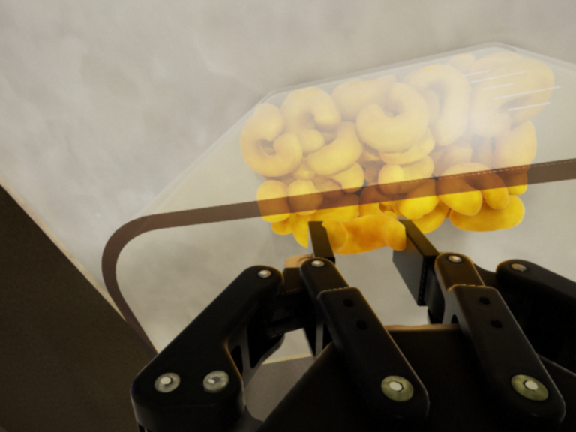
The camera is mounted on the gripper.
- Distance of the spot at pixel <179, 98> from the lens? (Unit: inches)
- The depth is 9.0 in.
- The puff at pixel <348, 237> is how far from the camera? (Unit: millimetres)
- 167 mm, roughly.
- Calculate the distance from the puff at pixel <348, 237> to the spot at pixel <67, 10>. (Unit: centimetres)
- roughly 20.8 cm
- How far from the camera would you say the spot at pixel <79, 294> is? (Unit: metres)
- Roughly 1.574 m from the viewpoint.
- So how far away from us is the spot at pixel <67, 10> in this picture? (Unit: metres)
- 0.211 m from the camera.
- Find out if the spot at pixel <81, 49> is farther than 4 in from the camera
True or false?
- True.
